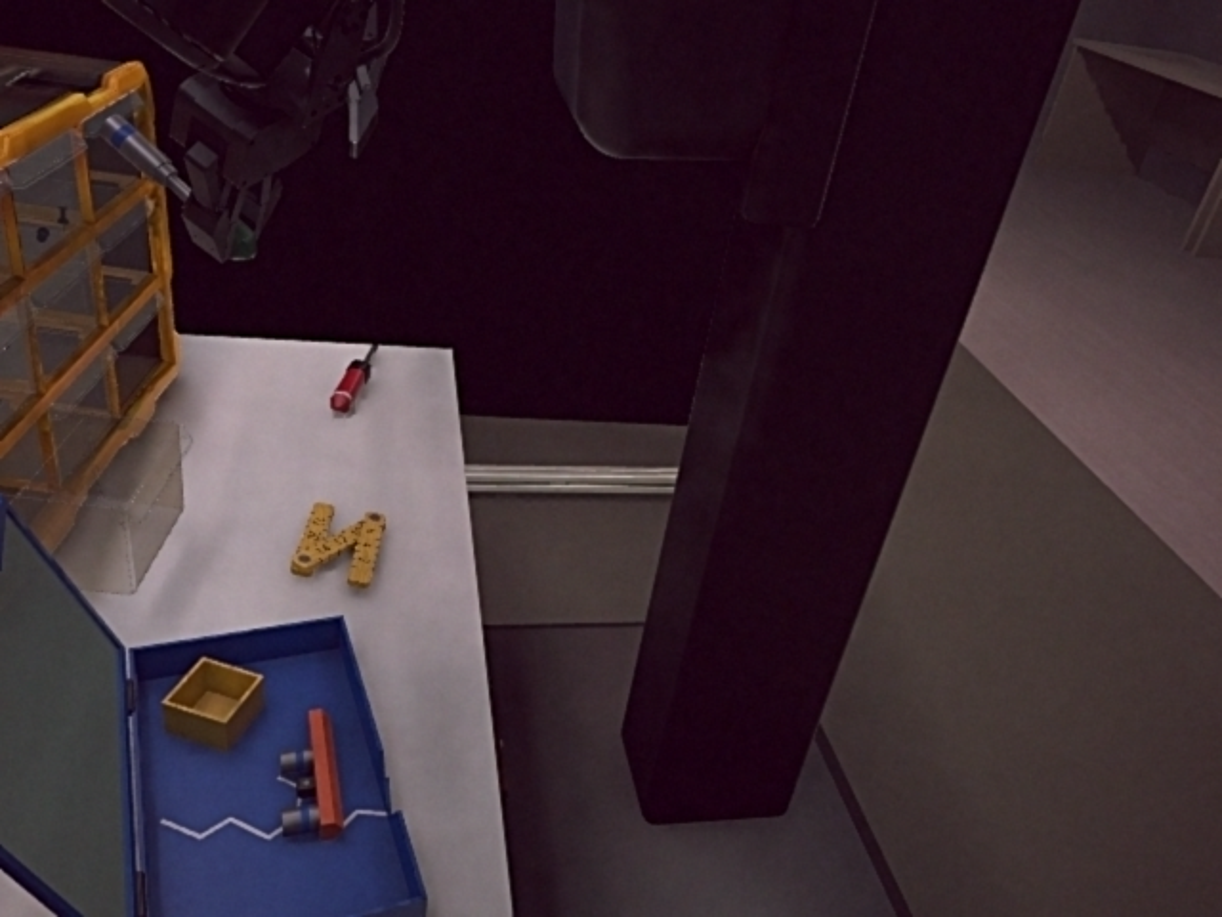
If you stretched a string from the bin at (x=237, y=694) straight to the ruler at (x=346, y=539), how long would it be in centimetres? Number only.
19.1
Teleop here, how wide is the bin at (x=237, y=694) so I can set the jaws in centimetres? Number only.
5.7
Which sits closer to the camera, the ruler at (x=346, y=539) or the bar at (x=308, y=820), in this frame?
bar
